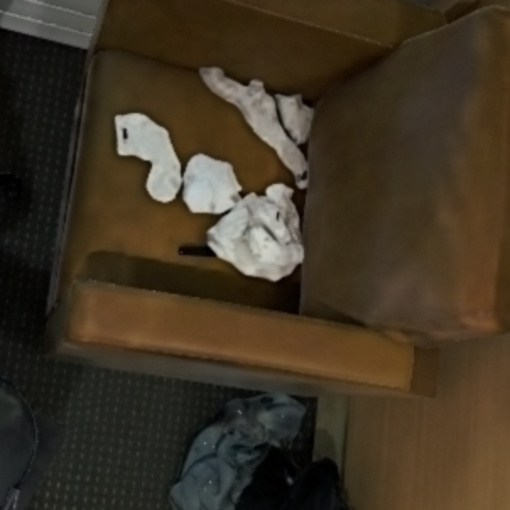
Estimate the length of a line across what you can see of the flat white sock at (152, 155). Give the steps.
Physical span ≈ 19.0 cm
Edge pixels: (123, 116), (178, 189)
Span in pixels = √((178 − 123)² + (189 − 116)²) = 91 px
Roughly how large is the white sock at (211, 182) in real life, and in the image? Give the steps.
Physical span ≈ 11.5 cm
Edge pixels: (211, 158), (211, 212)
Span in pixels = 212 − 158 = 54 px
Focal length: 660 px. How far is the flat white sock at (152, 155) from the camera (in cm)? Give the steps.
Distance = focal length × physical span / span in pixels = 660 × 19.0 / 91 = 137.8 cm
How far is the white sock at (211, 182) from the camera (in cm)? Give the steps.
Distance = focal length × physical span / span in pixels = 660 × 11.5 / 54 = 140.6 cm
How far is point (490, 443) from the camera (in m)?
1.21
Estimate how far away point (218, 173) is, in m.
1.39
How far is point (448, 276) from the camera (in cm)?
112.5
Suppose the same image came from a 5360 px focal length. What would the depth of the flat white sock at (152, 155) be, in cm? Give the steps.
Distance = focal length × physical span / span in pixels = 5360 × 19.0 / 91 = 1119.1 cm
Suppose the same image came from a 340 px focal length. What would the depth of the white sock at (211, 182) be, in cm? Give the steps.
Distance = focal length × physical span / span in pixels = 340 × 11.5 / 54 = 72.4 cm
